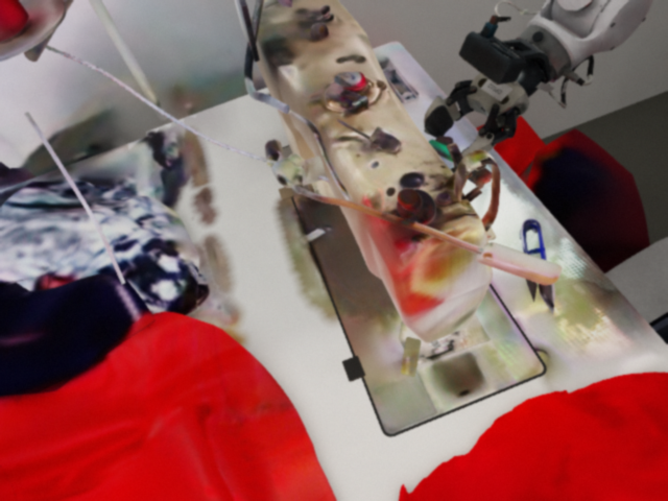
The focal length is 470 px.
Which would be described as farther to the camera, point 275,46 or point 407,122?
point 275,46

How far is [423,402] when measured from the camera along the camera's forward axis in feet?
1.562

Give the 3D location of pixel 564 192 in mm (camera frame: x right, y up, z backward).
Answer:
(523, 132, -1062)

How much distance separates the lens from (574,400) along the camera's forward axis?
1.447 ft

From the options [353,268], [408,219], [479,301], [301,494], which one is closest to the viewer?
[408,219]

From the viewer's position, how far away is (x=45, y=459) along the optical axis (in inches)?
18.34

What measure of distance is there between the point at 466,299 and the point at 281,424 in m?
0.230

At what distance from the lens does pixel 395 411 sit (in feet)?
1.561

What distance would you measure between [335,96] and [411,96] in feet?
1.287

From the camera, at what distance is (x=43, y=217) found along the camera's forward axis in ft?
2.185

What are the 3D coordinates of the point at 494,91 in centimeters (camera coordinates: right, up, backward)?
(20.6, 20.4, -60.0)

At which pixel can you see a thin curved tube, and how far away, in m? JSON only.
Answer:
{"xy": [299, 172], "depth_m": 0.432}

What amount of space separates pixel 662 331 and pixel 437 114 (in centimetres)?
61.6

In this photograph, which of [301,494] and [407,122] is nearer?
[407,122]

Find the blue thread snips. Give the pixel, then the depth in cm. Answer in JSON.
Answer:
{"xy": [527, 224], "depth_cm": 57.1}

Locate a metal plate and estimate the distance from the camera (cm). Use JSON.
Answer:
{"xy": [461, 382], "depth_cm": 48.0}

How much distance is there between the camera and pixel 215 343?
52.0 centimetres

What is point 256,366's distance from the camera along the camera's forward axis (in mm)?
508

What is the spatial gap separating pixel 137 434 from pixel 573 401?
0.430 metres

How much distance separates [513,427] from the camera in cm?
43.6

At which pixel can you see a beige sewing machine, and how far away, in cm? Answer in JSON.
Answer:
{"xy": [399, 301], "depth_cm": 36.3}
